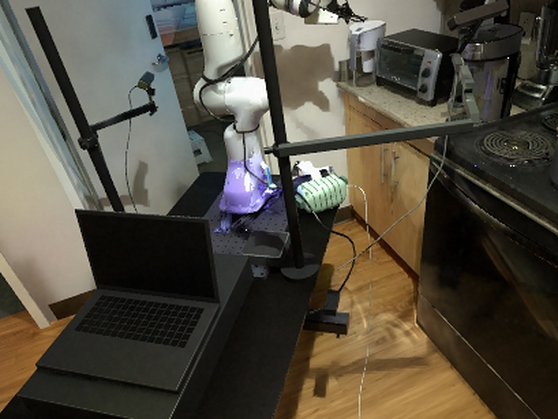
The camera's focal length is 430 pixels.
which farther the water filter pitcher at (362, 45) or the stove oven door at (546, 306) = the water filter pitcher
the spot at (169, 0) depth from viewpoint = 3.1 m
depth at the laptop at (161, 315) = 1.0 m
